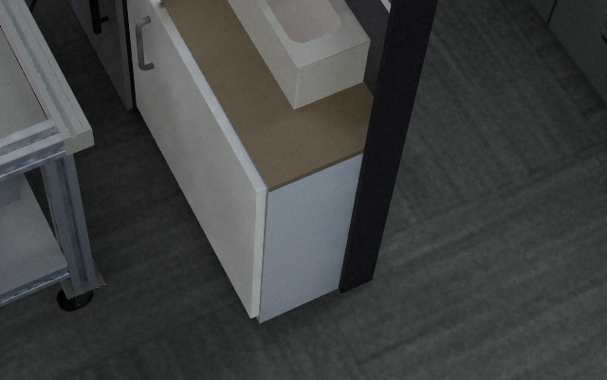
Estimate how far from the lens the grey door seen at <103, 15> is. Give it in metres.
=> roughly 2.14 meters
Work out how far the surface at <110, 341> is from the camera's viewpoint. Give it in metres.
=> roughly 2.09 meters
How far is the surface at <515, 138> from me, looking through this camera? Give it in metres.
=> roughly 2.33 meters
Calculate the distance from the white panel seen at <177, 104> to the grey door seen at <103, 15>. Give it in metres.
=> roughly 0.27 meters
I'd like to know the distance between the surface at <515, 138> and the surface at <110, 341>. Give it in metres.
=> roughly 0.81 meters
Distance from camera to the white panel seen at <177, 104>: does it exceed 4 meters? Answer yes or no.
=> no
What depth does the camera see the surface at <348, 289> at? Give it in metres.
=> roughly 2.15 meters
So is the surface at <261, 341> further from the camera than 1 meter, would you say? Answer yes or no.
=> yes
